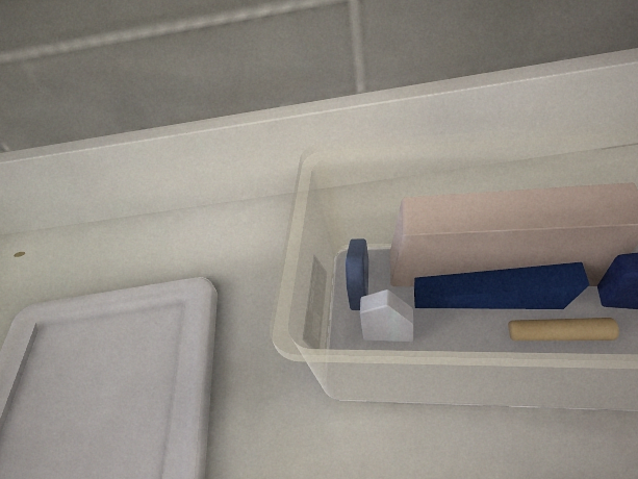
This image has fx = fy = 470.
Prompt: What's the camera depth reading for the pinkish-beige box at pixel <615, 231>? Roughly is fine.
Response: Approx. 0.35 m.

Prompt: What's the as-the-crow-flies distance from the dark blue slab at pixel <489, 284> to the slate-blue block at pixel <357, 267>? Roughly is fine.
Response: Approx. 0.11 m.

Prompt: If you stretched a string from pixel <10, 172> straight to the wooden peg at pixel <554, 329>, how long would it be? Roughly is fine.
Response: Approx. 0.56 m.

Prompt: Depth of the dark blue slab at pixel <489, 284> from the viewer? Roughly is fine.
Response: Approx. 0.40 m.

Prompt: Between the slate-blue block at pixel <357, 267> and pixel <67, 332>, which is at greater depth?
Response: Pixel <67, 332>.

